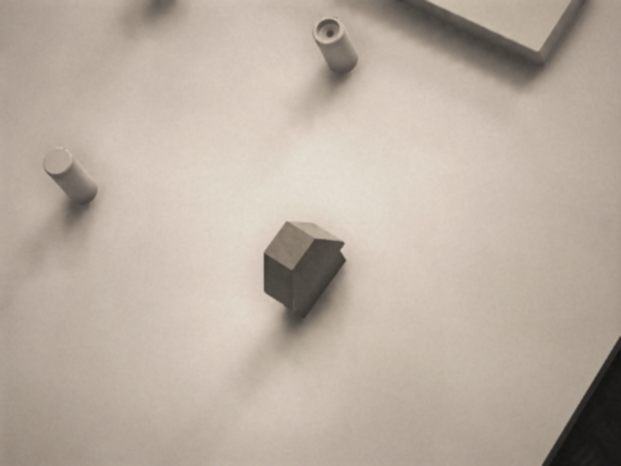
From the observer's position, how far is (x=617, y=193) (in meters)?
0.48

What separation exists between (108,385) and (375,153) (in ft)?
0.29

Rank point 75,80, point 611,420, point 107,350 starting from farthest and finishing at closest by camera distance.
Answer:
point 75,80
point 107,350
point 611,420

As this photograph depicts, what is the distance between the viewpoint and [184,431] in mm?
483

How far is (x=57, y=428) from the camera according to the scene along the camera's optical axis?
492mm

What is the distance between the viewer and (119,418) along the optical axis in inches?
19.23

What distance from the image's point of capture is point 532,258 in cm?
47.8

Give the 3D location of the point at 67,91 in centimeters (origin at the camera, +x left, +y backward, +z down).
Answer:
(6.5, -52.8, -3.8)

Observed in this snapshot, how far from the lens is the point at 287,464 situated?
473mm

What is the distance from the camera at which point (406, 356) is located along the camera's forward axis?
476 millimetres

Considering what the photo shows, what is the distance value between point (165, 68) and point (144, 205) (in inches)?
1.56

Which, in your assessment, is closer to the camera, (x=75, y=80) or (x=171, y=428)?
(x=171, y=428)

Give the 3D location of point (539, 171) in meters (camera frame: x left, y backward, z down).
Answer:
(-0.057, -0.486, -0.015)

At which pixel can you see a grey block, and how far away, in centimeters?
[302, 270], 46.8 centimeters

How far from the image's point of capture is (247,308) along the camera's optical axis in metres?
0.49

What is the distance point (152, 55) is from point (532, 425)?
147mm

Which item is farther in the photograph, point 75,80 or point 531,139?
point 75,80

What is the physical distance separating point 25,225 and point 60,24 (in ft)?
0.20
